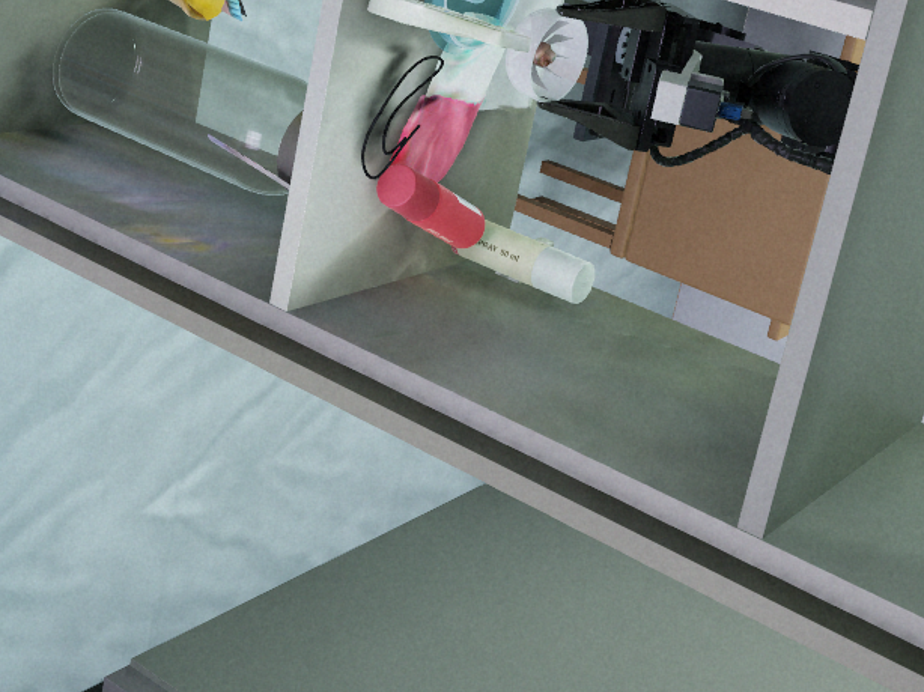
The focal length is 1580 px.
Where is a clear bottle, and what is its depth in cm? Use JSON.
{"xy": [206, 86], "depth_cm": 130.6}
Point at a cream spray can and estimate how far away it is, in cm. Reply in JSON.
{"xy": [498, 239], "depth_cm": 123.9}
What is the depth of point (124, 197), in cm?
127.5
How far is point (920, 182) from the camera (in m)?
0.961
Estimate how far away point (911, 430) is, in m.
1.131
